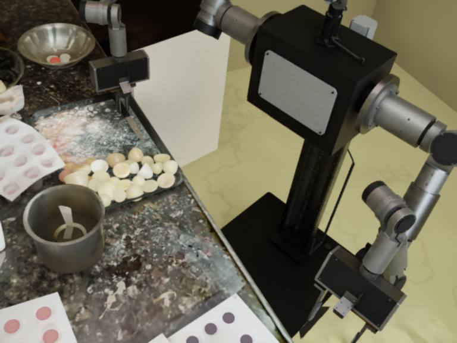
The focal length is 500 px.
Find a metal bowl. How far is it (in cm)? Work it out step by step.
Location: (31, 43)
Edge pixels: (17, 45), (95, 45)
Span in pixels = 95 − 17 = 78 px
Actual span ≈ 24.3 cm
Distance = focal length × actual span ÷ span in pixels = 500 × 24.3 ÷ 78 = 155.8 cm
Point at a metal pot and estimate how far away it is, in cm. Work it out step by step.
Location: (39, 227)
Edge pixels: (63, 184), (63, 273)
Span in pixels = 273 − 184 = 89 px
Actual span ≈ 20.2 cm
Distance = focal length × actual span ÷ span in pixels = 500 × 20.2 ÷ 89 = 113.5 cm
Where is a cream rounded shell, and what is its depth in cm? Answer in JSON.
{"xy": [163, 178], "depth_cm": 134.7}
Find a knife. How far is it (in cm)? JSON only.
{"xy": [137, 131], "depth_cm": 144.9}
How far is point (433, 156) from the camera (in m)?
1.064
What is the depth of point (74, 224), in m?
1.183
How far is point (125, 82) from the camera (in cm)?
141.3
